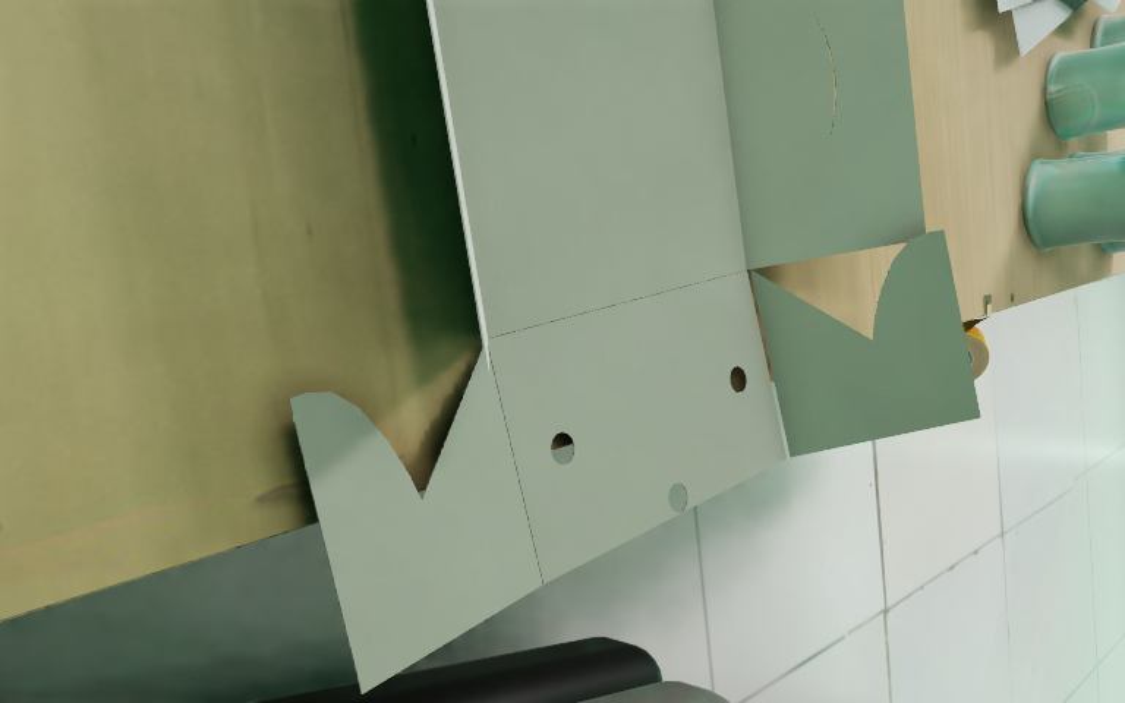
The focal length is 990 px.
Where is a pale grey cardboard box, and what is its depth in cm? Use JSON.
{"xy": [719, 107], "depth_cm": 33.9}
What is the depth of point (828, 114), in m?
0.346
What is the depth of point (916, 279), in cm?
34.3
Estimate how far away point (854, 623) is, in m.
1.005
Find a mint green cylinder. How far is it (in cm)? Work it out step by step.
Pixel: (1083, 199)
Edges: (1071, 158), (1077, 244)
Size in pixels = √((1077 − 1071)² + (244 − 158)²) = 86 px
Actual size ≈ 4.5 cm
Distance from the camera = focal length × actual size / size in pixels = 990 × 4.5 / 86 = 51.8 cm
